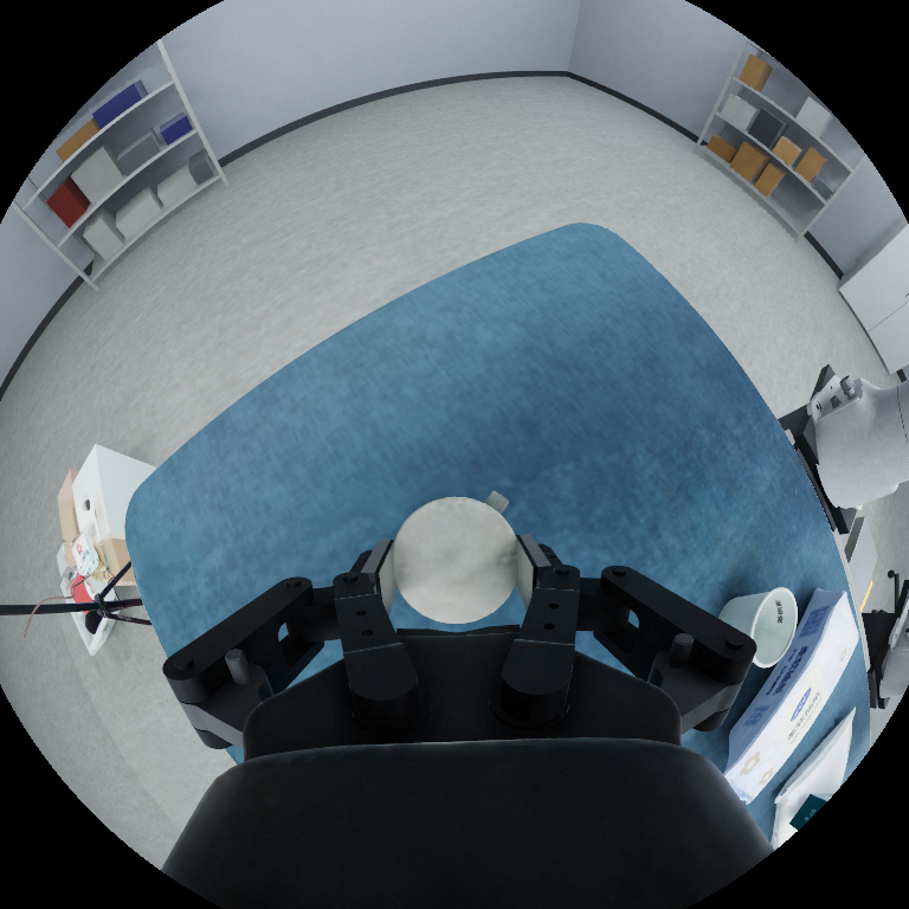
- From the end effector's own viewpoint, up or down to point at the tissue pack near x=764, y=701?
= down
- Side of the tissue pack near x=764, y=701 with respect to the end effector: left or right?
= right
- From the fingertips, how far forward (along the gripper axis) is the tissue pack near x=764, y=701 (mm)?
= 19
